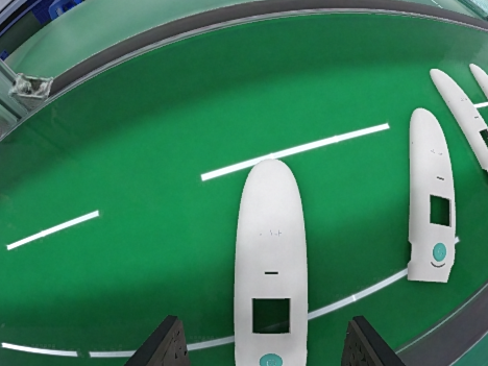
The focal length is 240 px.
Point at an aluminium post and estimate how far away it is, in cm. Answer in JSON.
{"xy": [10, 118], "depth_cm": 15.5}
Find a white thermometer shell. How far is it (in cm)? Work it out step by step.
Pixel: (266, 183)
Endpoints: (234, 273), (307, 273)
Size in pixels = 307 - 234 = 73 px
True size ~ 3.9 cm
Distance from the camera = focal length * true size / size in pixels = 240 * 3.9 / 73 = 12.8 cm
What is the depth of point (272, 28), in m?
0.193
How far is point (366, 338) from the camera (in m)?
0.061
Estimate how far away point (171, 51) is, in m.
0.185
